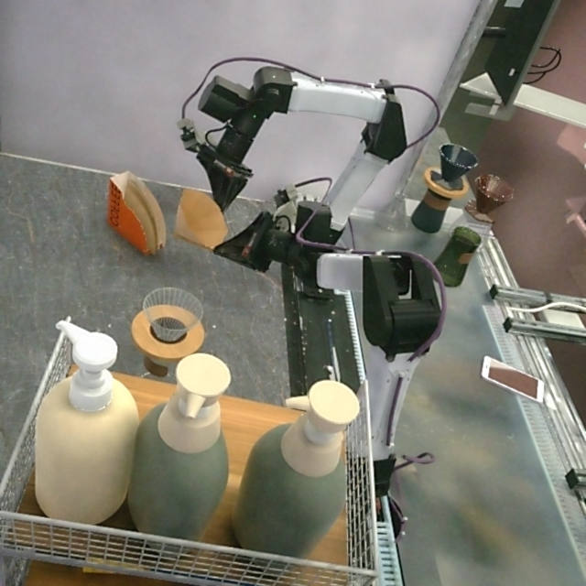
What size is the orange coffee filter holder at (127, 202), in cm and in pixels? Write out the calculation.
Physical span ≈ 16.7 cm
Endpoints: (117, 175), (140, 250)
Span in pixels = √((140 − 117)² + (250 − 175)²) = 78 px
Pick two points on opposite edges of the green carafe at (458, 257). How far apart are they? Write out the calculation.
Physical span ≈ 7.2 cm
Endpoints: (442, 250), (469, 263)
Span in pixels = √((469 − 442)² + (263 − 250)²) = 30 px
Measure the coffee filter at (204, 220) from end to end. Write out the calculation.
Physical span ≈ 10.2 cm
Endpoints: (177, 211), (227, 229)
Span in pixels = √((227 − 177)² + (229 − 211)²) = 53 px
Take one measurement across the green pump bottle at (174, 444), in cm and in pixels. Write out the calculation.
Physical span ≈ 7.4 cm
Endpoints: (134, 440), (227, 450)
Span in pixels = √((227 − 134)² + (450 − 440)²) = 94 px
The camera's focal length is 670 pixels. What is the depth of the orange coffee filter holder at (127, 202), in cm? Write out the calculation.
Distance = focal length × physical span ÷ span in pixels = 670 × 16.7 ÷ 78 = 143.4 cm
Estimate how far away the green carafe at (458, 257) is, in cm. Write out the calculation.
Distance = focal length × physical span ÷ span in pixels = 670 × 7.2 ÷ 30 = 160.8 cm
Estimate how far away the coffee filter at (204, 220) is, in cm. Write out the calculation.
Distance = focal length × physical span ÷ span in pixels = 670 × 10.2 ÷ 53 = 128.9 cm
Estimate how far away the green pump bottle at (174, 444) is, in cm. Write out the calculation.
Distance = focal length × physical span ÷ span in pixels = 670 × 7.4 ÷ 94 = 52.7 cm
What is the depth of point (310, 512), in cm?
49.8
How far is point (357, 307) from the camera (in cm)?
149.8
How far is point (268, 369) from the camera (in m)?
1.301
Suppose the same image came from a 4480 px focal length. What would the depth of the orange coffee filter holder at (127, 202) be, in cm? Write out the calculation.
Distance = focal length × physical span ÷ span in pixels = 4480 × 16.7 ÷ 78 = 959.2 cm
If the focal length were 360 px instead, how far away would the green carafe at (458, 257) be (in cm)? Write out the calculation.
Distance = focal length × physical span ÷ span in pixels = 360 × 7.2 ÷ 30 = 86.4 cm
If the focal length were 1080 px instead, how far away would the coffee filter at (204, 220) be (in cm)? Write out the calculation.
Distance = focal length × physical span ÷ span in pixels = 1080 × 10.2 ÷ 53 = 207.8 cm
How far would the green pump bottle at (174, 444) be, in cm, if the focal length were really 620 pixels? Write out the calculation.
Distance = focal length × physical span ÷ span in pixels = 620 × 7.4 ÷ 94 = 48.8 cm
